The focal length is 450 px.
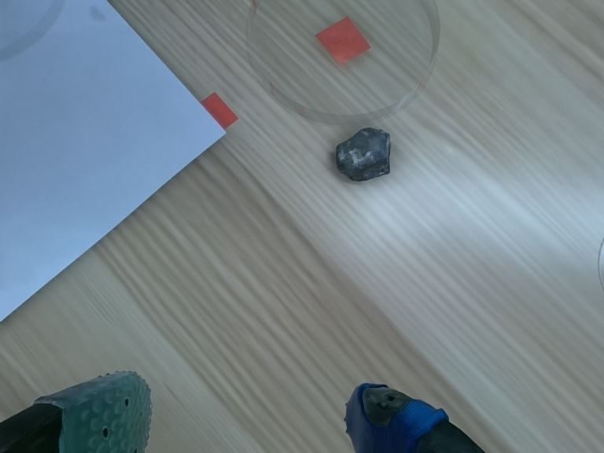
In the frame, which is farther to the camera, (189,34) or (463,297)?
(189,34)

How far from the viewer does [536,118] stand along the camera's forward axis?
22.6 cm

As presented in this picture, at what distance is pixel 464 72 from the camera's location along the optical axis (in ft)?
0.753

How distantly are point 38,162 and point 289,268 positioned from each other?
0.434 feet

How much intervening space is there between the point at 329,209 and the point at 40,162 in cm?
14.2

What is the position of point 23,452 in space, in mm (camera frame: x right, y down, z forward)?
(-48, 39, 78)

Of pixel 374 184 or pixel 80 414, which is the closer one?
pixel 80 414

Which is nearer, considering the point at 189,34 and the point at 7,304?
the point at 7,304

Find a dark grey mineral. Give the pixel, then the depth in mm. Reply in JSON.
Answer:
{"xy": [356, 163], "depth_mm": 208}

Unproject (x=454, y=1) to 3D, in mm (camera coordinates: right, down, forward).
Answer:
(81, -119, 236)

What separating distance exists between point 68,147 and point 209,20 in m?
0.096

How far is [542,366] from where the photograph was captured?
206 millimetres

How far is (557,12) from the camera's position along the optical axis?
0.236m

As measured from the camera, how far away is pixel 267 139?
222 millimetres

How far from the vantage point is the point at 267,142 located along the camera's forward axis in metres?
0.222

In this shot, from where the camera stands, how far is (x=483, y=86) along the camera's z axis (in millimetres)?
228

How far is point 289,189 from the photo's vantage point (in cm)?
21.8

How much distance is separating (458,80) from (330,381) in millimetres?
162
